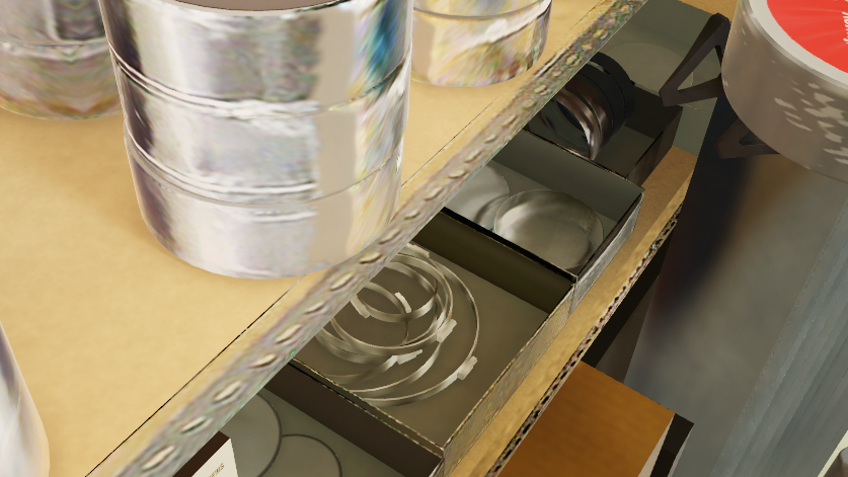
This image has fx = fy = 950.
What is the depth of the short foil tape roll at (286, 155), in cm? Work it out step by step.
Physical size ≈ 12.4 cm
Edge pixels: (126, 127), (408, 118)
Size in the image = √((408 - 126)² + (127 - 118)²) = 282 px
Depth = focal length · physical size / size in the image = 950 · 12.4 / 282 = 41.8 cm
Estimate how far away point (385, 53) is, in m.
0.41
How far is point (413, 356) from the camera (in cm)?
104.6
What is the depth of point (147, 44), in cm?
37.4
